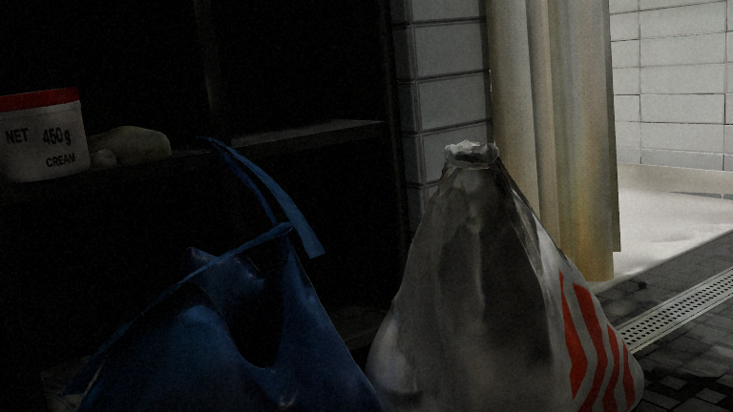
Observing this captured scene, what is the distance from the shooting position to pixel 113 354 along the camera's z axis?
64.9 cm

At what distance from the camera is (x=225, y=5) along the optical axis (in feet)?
3.189

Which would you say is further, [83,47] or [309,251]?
[83,47]

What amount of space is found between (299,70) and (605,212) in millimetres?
544

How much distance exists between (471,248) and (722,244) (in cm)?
97.5

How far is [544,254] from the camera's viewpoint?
68.4 centimetres

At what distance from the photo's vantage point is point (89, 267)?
91.2 centimetres

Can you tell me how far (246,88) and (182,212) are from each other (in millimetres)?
216

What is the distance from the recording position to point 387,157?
3.073 feet

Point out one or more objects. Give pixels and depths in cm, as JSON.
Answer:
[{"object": "blue plastic bag", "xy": [183, 359], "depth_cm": 63.1}]

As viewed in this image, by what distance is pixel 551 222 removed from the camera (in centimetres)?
101.5

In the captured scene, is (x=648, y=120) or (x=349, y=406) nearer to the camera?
(x=349, y=406)

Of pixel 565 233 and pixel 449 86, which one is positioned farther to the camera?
pixel 565 233

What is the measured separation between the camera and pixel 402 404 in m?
0.746

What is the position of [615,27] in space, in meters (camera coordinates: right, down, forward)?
(0.690, -0.497, 1.813)

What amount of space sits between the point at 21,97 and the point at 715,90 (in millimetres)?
1568

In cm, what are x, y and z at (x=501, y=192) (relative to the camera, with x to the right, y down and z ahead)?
(13.9, -1.4, 67.0)

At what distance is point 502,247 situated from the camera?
648mm
